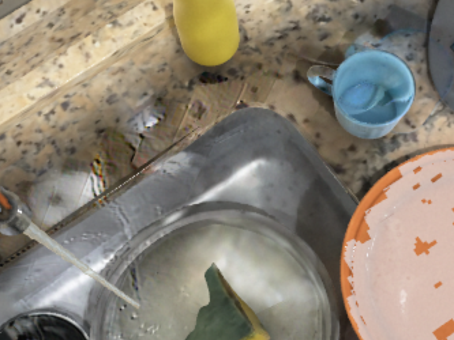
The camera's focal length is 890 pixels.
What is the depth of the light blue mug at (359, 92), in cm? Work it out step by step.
Physical size ~ 8.0 cm
Edge pixels: (335, 110), (404, 61)
Size in pixels = sqrt((404 - 335)**2 + (110 - 61)**2) = 85 px
Distance from the camera = focal length * physical size / size in pixels = 890 * 8.0 / 85 = 83.8 cm
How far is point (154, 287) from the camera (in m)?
0.966
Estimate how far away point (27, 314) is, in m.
0.979
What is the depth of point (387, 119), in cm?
89.5
